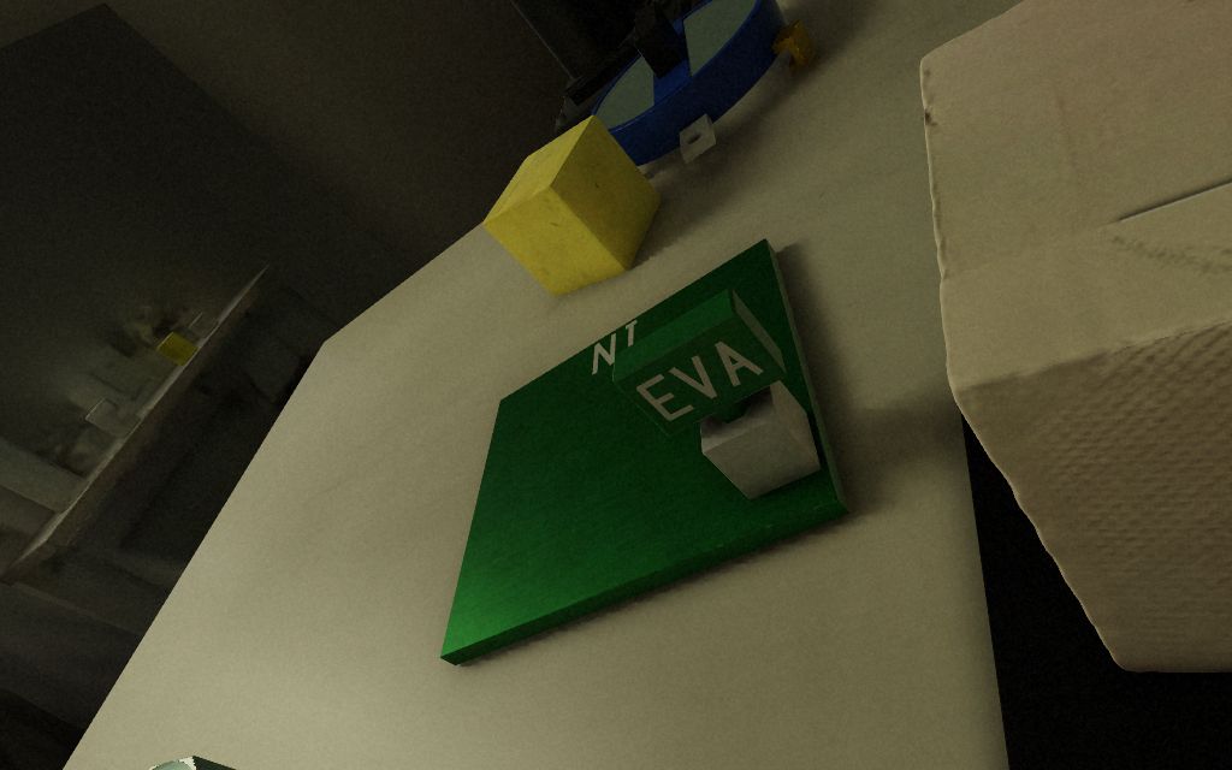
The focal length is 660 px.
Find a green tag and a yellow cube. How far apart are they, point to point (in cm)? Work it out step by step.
Green tag: at (741, 356), depth ≈ 15.8 cm
Yellow cube: at (579, 237), depth ≈ 33.9 cm
Gap in the image plane ≈ 8.4 cm
Depth gap = 33.9 − 15.8 = 18.1 cm
Total distance = √(gap in the image plane² + depth gap²) = √(8.4² + 18.1²) = 20.0 cm
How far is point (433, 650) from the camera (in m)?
0.251
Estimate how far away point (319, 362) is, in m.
0.684
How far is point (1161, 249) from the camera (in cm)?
6.5
